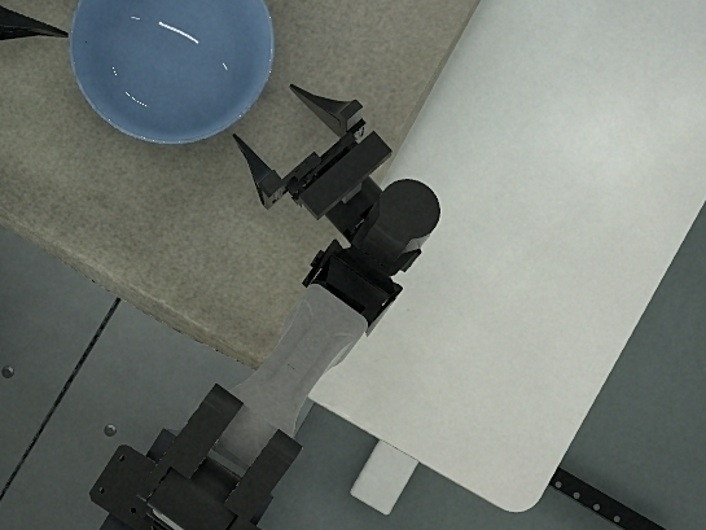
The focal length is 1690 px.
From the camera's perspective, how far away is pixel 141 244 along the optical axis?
1.710 metres

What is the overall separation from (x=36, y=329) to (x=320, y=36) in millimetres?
920

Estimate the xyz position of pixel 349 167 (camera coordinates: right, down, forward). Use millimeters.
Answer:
(-3, -87, 1518)

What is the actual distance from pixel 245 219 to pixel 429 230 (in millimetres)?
267

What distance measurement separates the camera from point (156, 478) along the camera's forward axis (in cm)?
140.2

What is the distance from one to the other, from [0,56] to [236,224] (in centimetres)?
29.8

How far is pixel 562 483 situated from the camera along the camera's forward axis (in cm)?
248.5

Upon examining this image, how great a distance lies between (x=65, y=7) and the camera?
68.11 inches

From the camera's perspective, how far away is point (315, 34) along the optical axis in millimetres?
1744

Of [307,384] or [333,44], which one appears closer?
[307,384]

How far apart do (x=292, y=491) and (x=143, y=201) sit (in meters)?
0.889

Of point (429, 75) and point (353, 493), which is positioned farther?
point (353, 493)

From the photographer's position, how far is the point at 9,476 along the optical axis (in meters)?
2.461

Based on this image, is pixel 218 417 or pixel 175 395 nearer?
pixel 218 417

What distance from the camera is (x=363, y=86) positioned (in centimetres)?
174.2

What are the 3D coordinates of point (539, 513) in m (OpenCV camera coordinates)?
(0.276, 0.368, 2.521)

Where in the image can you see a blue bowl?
(136, 43)

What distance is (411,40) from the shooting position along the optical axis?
5.742 feet
